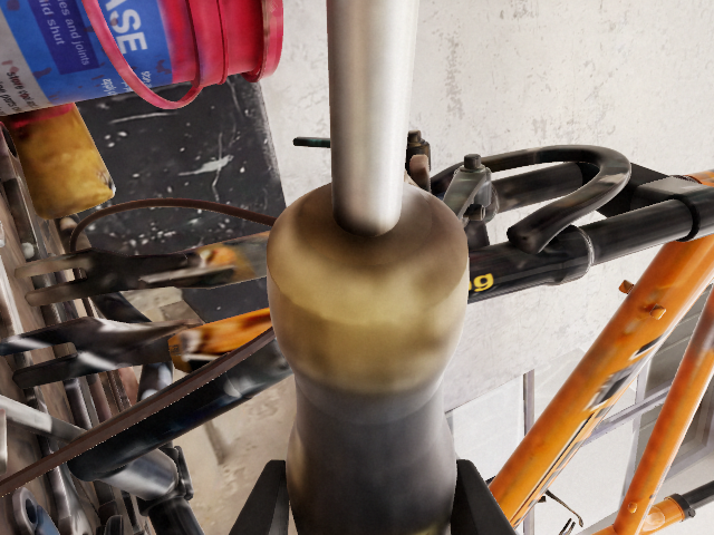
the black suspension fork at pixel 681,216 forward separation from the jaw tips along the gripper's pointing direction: 9.9 inches
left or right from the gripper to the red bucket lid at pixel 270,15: Left
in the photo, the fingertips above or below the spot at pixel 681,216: Below
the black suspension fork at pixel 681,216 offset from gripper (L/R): Right by 8.2 inches
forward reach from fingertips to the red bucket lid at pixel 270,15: 12.0 inches
